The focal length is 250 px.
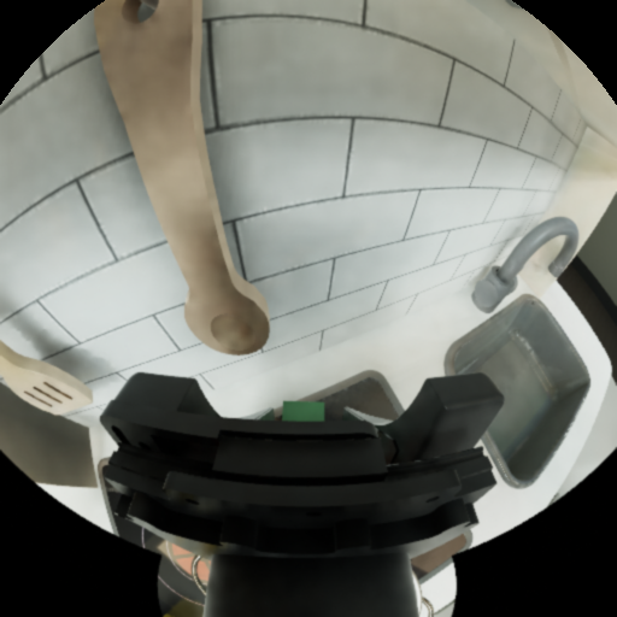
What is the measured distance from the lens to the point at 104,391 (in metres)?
0.134

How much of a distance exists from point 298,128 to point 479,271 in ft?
0.926

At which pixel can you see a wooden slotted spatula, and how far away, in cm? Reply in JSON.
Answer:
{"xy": [46, 395], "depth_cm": 7.7}

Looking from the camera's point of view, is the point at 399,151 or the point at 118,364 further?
the point at 118,364

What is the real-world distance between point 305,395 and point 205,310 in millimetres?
134

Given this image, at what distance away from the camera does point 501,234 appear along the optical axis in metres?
0.209

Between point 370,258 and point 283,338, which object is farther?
point 283,338

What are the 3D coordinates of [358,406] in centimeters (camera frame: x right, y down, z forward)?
(4.0, 7.9, 19.2)

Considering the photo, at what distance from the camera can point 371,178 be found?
0.102m

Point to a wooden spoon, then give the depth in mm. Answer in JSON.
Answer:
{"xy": [141, 84], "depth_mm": 29}

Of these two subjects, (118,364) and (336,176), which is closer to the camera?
(336,176)

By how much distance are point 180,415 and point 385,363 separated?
0.663ft

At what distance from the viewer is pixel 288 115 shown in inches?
2.64

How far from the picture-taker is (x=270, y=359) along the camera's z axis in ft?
0.646

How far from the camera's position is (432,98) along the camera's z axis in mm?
74

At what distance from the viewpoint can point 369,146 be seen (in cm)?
8.8

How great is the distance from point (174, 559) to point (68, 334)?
18.1cm

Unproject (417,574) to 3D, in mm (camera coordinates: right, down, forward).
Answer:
(83, 203, 104)

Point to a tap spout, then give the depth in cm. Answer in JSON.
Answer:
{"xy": [523, 254], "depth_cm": 18.7}

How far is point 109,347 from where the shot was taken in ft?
0.357
